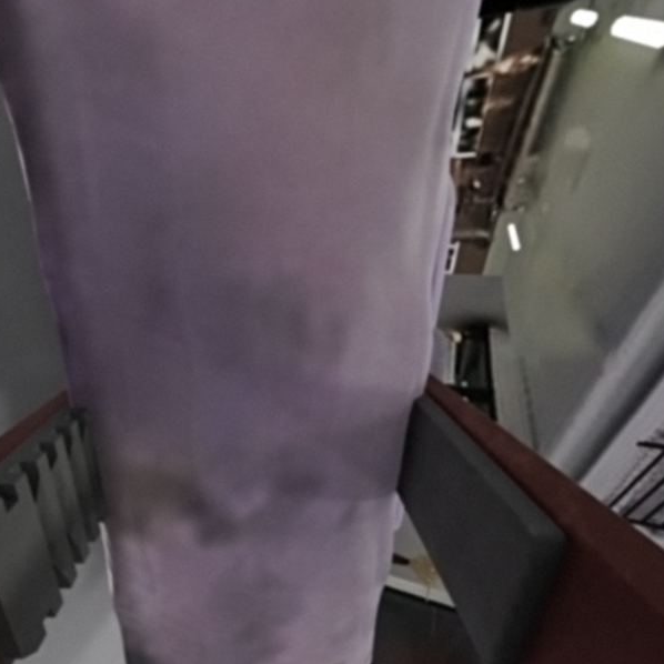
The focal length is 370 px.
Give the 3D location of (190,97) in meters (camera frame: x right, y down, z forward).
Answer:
(-0.016, -0.024, 0.041)

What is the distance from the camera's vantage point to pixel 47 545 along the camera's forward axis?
35 millimetres

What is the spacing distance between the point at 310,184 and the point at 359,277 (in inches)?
0.48

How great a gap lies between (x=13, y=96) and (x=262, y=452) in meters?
0.05

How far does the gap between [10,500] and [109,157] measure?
3.9cm

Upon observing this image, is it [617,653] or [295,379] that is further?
[295,379]

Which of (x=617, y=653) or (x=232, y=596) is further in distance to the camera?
(x=232, y=596)

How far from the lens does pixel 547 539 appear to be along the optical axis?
0.115 feet

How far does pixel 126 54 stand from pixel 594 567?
6.4cm

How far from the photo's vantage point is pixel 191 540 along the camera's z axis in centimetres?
5.3

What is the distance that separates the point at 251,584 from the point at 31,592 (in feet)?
0.12

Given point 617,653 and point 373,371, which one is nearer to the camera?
point 617,653

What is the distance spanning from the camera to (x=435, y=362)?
7.5 centimetres

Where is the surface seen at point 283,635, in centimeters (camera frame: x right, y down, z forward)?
(-1.0, 5.9, 6.3)

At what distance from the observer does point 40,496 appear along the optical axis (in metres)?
0.03

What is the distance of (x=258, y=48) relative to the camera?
0.139 feet

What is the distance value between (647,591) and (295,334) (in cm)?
3.8

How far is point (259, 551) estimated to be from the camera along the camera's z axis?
0.06m

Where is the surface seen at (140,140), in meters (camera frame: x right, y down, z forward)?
(-0.022, -0.020, 0.041)

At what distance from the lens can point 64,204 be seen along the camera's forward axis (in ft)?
0.13

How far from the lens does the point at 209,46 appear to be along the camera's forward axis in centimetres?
4.1
